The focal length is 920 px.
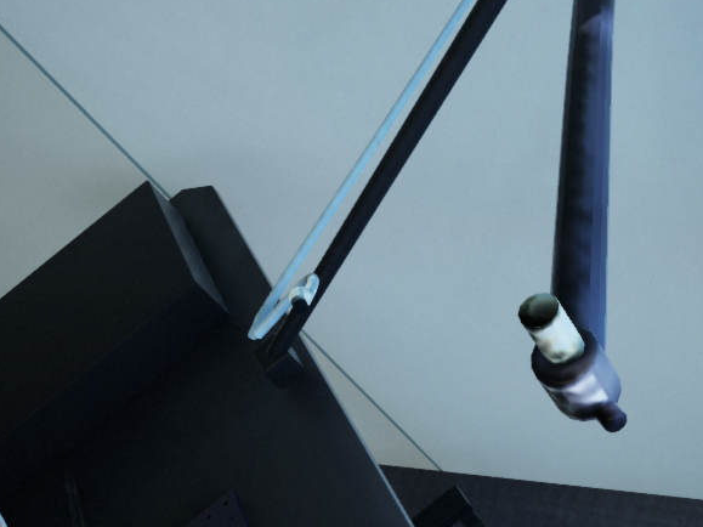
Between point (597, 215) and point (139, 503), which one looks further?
point (139, 503)

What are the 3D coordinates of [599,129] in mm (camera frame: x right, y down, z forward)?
(125, -68, 462)

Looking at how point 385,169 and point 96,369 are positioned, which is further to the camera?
point 96,369

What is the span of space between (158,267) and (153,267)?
0.011m

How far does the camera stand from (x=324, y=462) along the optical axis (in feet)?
3.371

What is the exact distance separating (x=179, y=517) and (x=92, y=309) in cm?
38.6

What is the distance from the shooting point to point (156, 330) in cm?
126.0

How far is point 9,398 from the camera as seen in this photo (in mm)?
1304

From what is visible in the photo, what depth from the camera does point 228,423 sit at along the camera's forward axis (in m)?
1.157

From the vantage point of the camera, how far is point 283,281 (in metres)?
0.507

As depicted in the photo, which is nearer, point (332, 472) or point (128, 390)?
point (332, 472)

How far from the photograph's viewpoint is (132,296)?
1305 millimetres

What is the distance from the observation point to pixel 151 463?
118.8 cm

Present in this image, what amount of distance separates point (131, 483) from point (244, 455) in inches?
7.15

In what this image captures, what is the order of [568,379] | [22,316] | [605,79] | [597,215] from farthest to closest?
1. [22,316]
2. [605,79]
3. [597,215]
4. [568,379]

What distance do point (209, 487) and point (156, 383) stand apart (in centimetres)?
24.5

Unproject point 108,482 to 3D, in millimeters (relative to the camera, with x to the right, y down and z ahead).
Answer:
(-321, 290, 1208)

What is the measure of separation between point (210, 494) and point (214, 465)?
1.61 inches

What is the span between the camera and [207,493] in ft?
3.594

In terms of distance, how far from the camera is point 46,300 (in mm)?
1439

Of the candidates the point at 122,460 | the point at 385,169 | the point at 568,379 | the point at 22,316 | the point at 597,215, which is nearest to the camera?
the point at 568,379

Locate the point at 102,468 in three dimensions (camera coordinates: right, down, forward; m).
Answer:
(-0.337, 0.277, 1.235)

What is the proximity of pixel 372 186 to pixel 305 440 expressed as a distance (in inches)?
12.56
